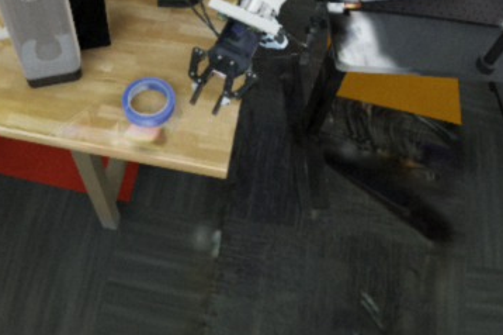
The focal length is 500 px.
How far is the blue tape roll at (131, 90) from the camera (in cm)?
98.1
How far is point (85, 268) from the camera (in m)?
1.519
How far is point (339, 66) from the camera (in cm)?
101.6
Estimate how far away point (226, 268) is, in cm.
159.9
